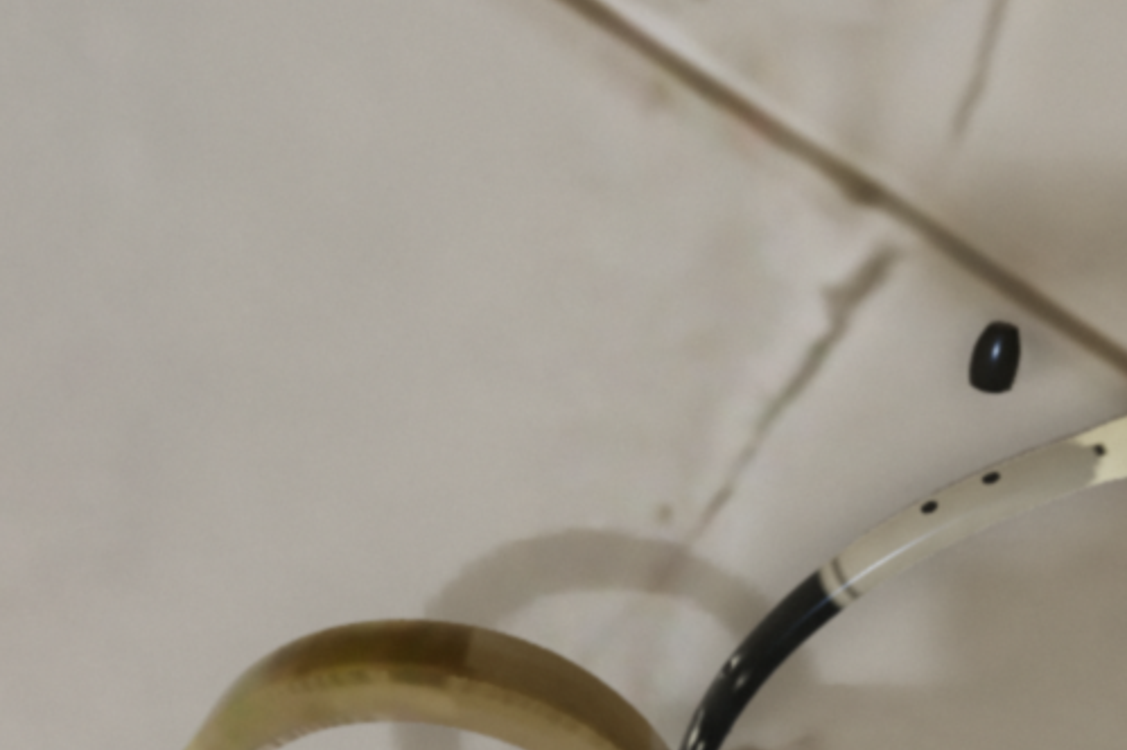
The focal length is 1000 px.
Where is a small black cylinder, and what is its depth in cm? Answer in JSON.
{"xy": [985, 367], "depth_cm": 16.1}
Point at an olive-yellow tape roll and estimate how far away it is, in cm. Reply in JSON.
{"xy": [378, 656], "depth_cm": 12.9}
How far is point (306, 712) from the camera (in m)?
0.131
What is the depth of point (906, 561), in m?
0.170
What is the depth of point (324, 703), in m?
0.130
